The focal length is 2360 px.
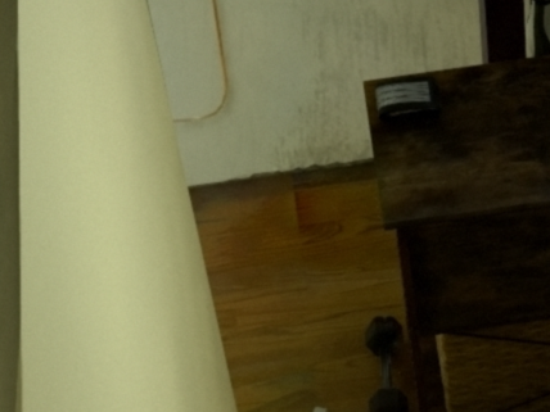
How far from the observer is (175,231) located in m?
3.402

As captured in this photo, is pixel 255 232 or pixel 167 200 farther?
pixel 255 232

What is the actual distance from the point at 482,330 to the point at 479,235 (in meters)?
0.191

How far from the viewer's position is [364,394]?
4794 millimetres

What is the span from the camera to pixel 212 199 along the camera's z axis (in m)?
5.196

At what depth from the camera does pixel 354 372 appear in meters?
4.834

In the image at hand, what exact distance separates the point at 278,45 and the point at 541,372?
4.285ft

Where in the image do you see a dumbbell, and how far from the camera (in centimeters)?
(383, 345), 480.5 centimeters

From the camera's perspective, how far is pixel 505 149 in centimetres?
415.7

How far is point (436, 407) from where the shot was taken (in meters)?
4.636

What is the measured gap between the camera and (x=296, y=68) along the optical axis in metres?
5.417

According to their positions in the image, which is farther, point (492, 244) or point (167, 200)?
point (492, 244)

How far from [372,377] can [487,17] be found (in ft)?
2.523

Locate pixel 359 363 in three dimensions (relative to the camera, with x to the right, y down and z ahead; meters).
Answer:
(0.173, 0.325, 4.848)

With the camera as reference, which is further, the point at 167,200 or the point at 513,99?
the point at 513,99

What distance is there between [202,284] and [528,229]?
88.4 cm

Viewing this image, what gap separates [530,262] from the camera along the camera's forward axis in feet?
14.386

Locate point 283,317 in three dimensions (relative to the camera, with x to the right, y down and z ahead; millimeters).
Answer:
(17, 234, 4952)
